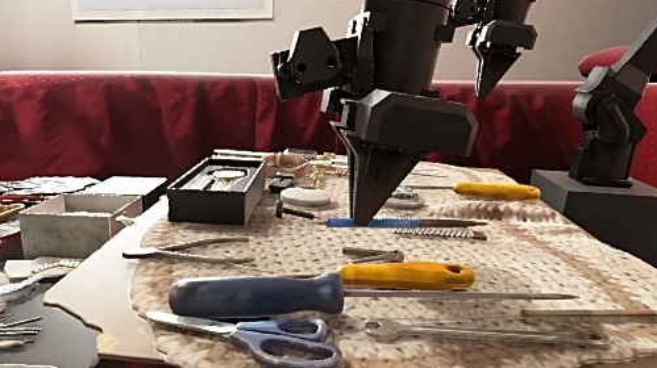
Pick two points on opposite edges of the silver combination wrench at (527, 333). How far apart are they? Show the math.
True span: about 14.0 cm
Opposite edges: (377, 328), (609, 337)
Apparent span = sqrt((609 - 377)^2 + (337 - 328)^2) = 232 px
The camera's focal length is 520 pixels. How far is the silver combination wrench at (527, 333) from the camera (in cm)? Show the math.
Depth = focal length * true span / apparent span = 520 * 14.0 / 232 = 31.4 cm
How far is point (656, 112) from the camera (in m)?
0.88
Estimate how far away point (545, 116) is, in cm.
89.6
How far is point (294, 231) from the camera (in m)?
0.49
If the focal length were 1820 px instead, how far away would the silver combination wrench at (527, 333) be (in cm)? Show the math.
Depth = focal length * true span / apparent span = 1820 * 14.0 / 232 = 109.8 cm
